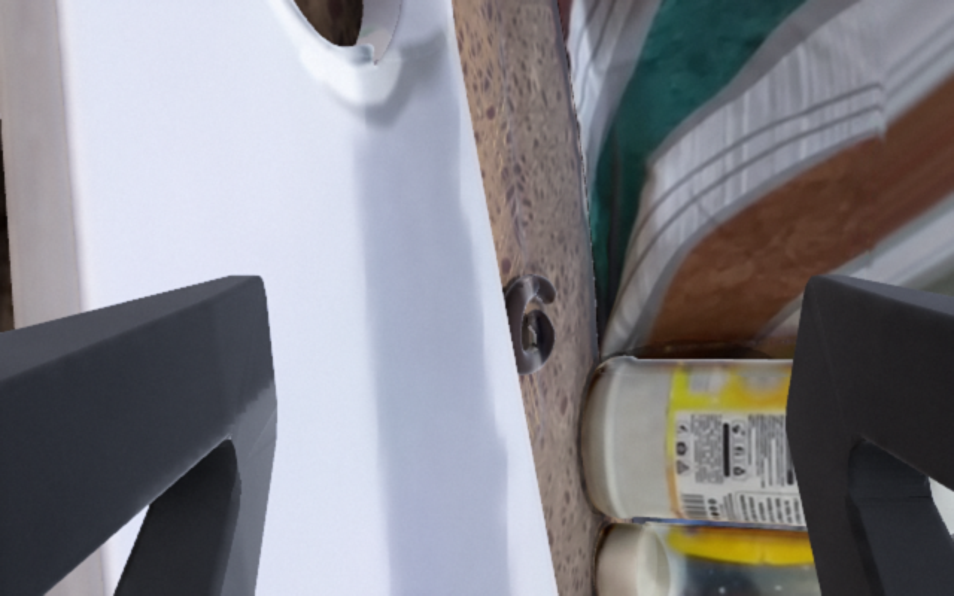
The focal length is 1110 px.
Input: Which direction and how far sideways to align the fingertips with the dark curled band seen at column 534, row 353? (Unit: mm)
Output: 20 millimetres right
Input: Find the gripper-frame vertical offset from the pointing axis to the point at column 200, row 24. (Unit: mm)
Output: 12 millimetres down
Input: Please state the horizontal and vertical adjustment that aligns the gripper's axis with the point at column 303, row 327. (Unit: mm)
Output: 42 millimetres left, 72 millimetres down
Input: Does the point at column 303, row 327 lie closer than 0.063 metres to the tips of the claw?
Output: Nope
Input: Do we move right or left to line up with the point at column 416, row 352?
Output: Left
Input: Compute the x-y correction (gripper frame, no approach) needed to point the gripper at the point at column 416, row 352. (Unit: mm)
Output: 20 millimetres left, 104 millimetres down
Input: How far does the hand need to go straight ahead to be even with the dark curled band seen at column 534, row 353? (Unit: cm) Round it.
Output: Roughly 34 centimetres
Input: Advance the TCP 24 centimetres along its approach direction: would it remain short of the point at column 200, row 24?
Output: Nope
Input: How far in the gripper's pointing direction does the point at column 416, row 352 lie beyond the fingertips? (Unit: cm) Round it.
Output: Roughly 17 centimetres
